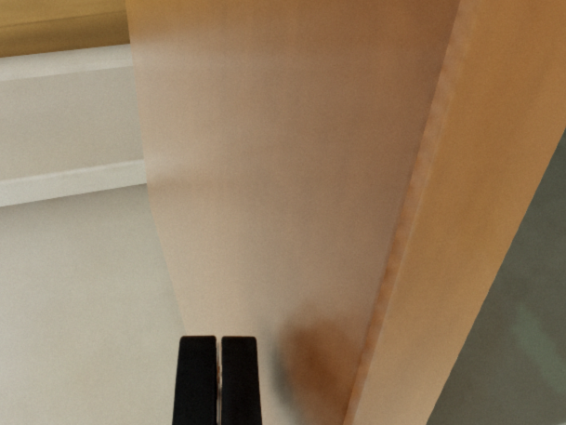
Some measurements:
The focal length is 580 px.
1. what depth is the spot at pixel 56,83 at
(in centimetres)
That's 50.0 cm.
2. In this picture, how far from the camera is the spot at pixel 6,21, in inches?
Approximately 19.1 in.
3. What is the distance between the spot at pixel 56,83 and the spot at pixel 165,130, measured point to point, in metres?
Straight line: 0.350 m.
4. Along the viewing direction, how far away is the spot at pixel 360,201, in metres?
Roughly 0.064 m from the viewpoint.
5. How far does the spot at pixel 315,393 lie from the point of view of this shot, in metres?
The depth is 0.092 m.
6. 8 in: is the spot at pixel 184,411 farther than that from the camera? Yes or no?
No
